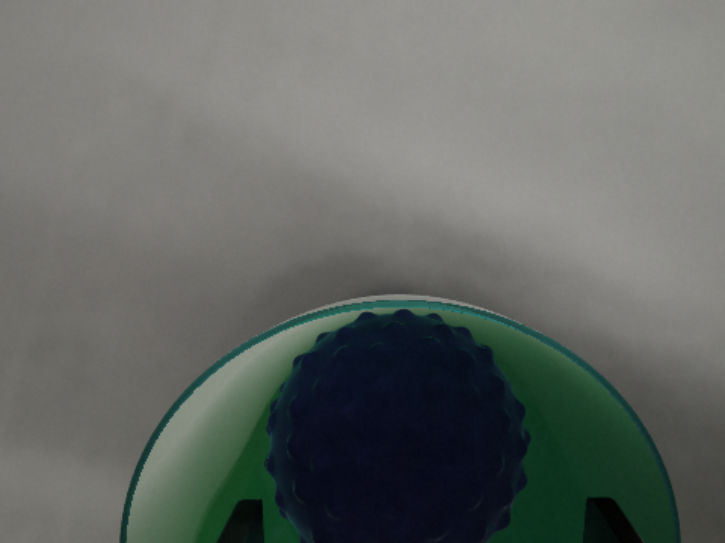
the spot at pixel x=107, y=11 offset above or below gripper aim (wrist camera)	0.153 m up
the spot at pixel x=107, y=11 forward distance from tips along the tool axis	0.072 m
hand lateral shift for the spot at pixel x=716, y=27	0.113 m to the right
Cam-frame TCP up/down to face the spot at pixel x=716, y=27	up
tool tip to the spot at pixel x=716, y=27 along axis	0.073 m
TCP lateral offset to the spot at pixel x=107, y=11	0.114 m to the left
